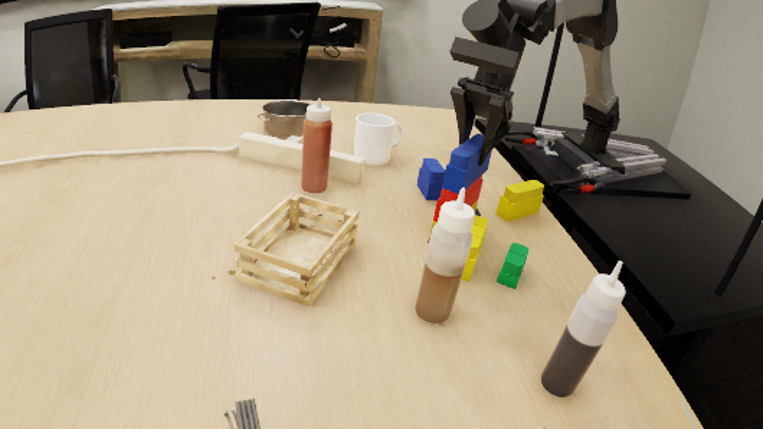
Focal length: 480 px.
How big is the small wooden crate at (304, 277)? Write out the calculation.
Physical span ~ 13.6 cm
Opposite edges: (250, 228), (342, 262)
Apparent span = sqrt((342 - 250)**2 + (262 - 228)**2) = 98 px
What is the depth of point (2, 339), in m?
0.492
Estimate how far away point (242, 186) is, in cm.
84.2
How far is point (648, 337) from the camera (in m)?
1.229
